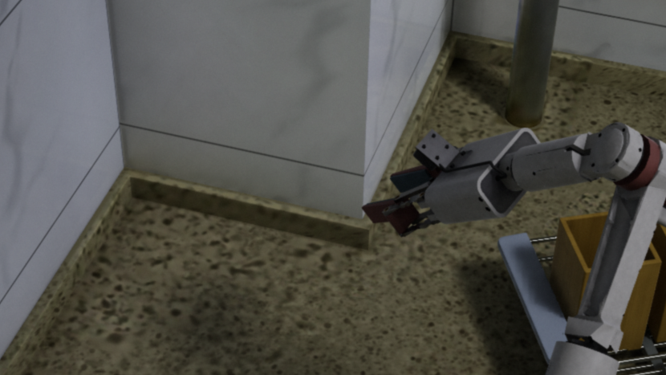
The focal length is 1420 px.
Determine whether the surface at column 566, row 342 is positioned farther from the camera than the grey pipe seen at column 541, row 25. no
Which sits closer to the camera, the surface at column 424, row 301 or the surface at column 594, row 58, in this frame? Tell me briefly. Should be the surface at column 424, row 301.
How far off is the grey pipe seen at column 541, row 25 from the surface at column 424, row 301? Give it in meters. Tell me briefly. About 0.40 meters.
How far from the surface at column 86, row 328 is the surface at column 144, row 261? Give it in meters. Tell me briefly. Estimated: 0.12 meters.
camera to the surface at column 86, row 328 distance pls
Give it in meters. Tell me briefly. Close to 1.64 meters.
How far is the surface at column 393, row 162 from the surface at column 462, row 302? Give it in meters. Tell me briefly. ~0.23 meters
